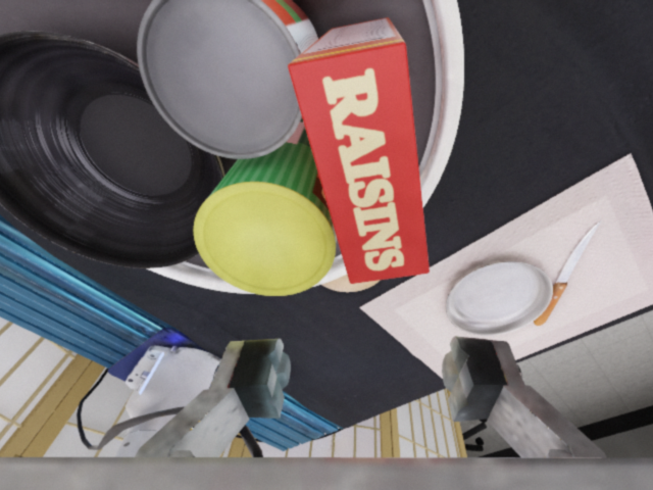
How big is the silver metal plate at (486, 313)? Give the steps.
Actual size ≈ 16.3 cm
Opposite edges: (446, 298), (551, 298)
Size in pixels = 551 − 446 = 105 px
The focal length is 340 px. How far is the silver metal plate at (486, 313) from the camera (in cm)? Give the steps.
Distance from the camera = focal length × actual size / size in pixels = 340 × 16.3 / 105 = 52.8 cm
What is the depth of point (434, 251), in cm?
50.2
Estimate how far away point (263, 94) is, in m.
0.137
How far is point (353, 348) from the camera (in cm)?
64.1
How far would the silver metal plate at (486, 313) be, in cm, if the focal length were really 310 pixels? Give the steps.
Distance from the camera = focal length × actual size / size in pixels = 310 × 16.3 / 105 = 48.1 cm
